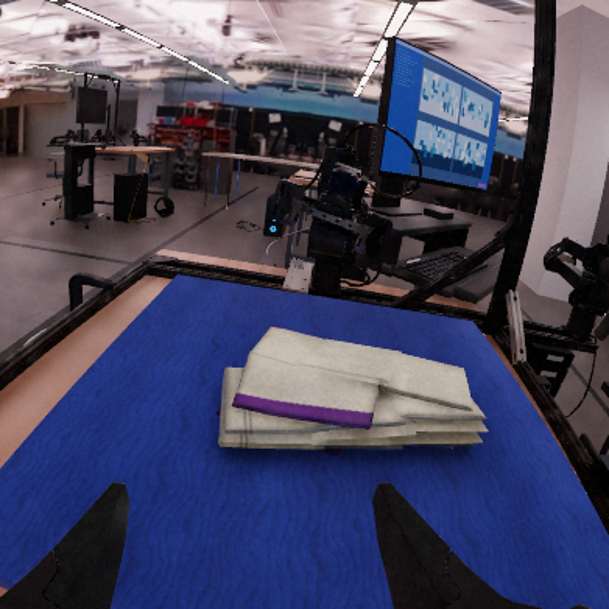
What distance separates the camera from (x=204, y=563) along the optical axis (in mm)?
189

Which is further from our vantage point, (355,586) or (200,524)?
(200,524)

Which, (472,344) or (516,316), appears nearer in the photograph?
(472,344)

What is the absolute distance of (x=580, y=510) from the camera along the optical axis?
9.96 inches

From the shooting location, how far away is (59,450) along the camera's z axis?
0.23m

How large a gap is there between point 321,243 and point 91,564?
26.59 inches

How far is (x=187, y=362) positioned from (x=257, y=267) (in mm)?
573

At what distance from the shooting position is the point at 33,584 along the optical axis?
64 millimetres

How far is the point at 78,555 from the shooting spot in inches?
3.05

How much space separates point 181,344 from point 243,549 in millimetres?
242

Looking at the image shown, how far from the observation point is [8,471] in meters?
0.20

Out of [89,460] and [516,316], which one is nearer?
[89,460]

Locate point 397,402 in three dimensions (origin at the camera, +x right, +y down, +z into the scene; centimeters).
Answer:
(7.6, 7.8, 31.1)

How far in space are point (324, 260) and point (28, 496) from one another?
64.4cm

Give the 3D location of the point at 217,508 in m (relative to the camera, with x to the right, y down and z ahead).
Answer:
(-0.051, 0.130, 0.228)

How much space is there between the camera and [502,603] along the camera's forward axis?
0.233 feet

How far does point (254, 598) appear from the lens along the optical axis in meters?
0.17
